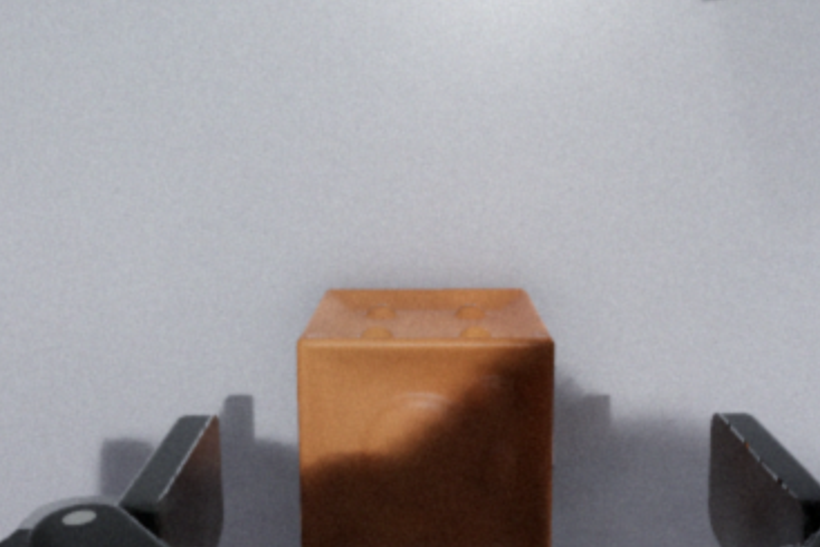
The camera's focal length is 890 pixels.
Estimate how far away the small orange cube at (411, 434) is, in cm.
18.7
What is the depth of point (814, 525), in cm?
11.7
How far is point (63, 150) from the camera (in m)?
0.23
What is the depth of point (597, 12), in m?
0.23
